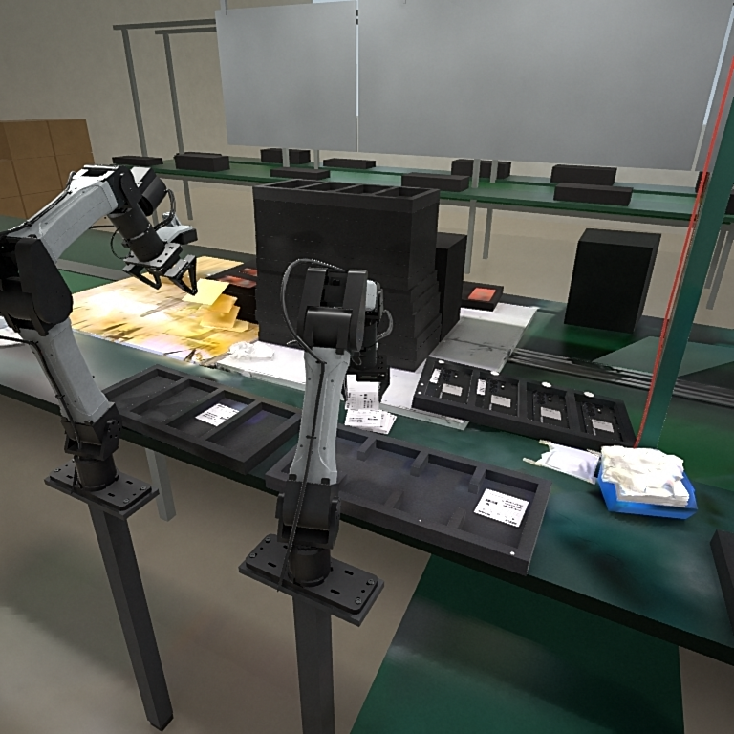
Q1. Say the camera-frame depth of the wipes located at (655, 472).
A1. The camera is 989 mm from the wipes located at (655, 472).

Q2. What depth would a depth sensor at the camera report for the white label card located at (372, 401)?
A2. Roughly 1207 mm.

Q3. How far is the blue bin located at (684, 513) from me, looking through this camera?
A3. The camera is 949 mm from the blue bin located at (684, 513).

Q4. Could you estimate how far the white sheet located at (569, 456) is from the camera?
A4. The white sheet located at (569, 456) sits about 1135 mm away.

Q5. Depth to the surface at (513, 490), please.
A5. Close to 1027 mm.

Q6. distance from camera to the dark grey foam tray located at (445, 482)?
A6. About 1049 mm from the camera.

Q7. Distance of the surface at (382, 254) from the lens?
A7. Around 1362 mm.

